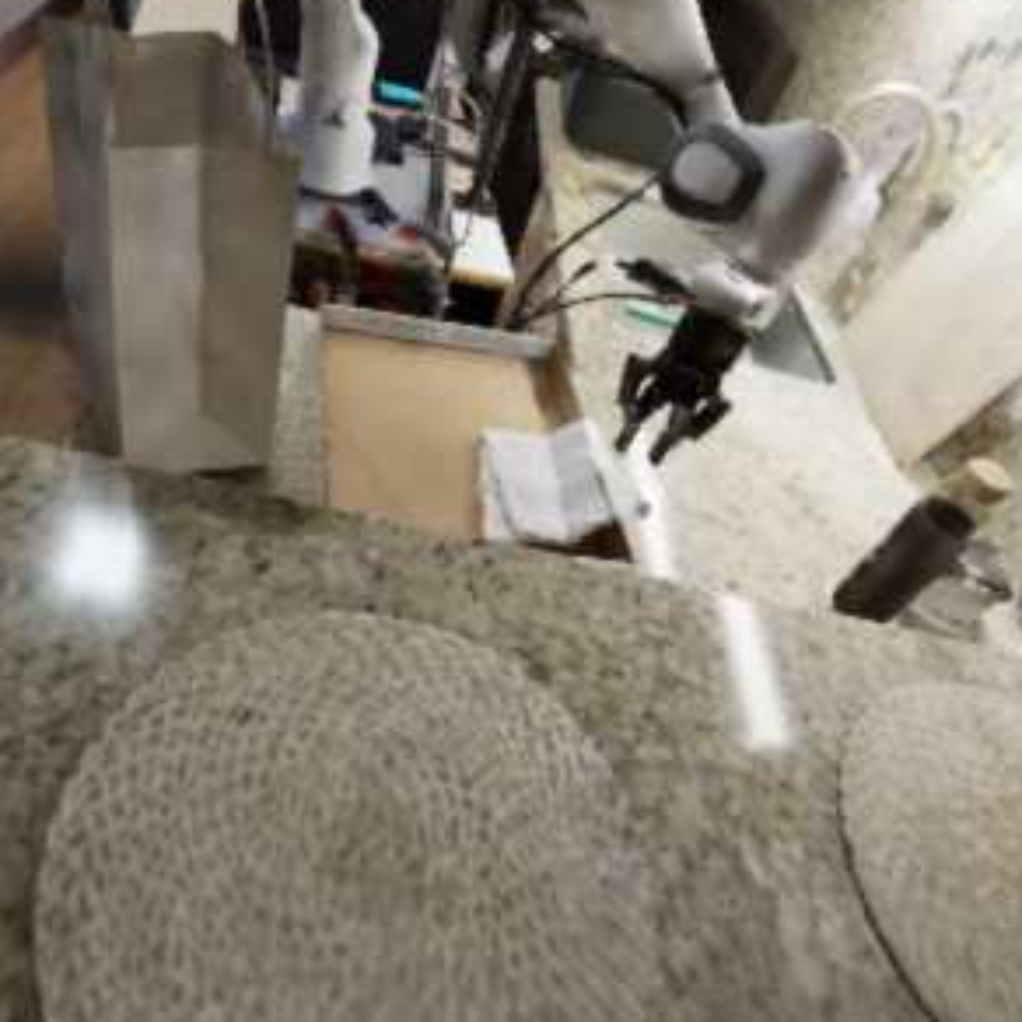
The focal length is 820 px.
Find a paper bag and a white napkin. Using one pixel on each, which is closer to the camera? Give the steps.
Paper bag: at (197, 278), depth: about 67.1 cm
White napkin: at (558, 505), depth: about 92.1 cm
Depths: 67.1 < 92.1
Answer: paper bag
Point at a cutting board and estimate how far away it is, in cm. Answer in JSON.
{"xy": [992, 330], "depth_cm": 115.9}
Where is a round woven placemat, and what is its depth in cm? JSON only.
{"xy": [1013, 922], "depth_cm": 61.6}
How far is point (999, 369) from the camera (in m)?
1.128
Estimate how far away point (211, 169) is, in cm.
60.9
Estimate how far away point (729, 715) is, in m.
0.675
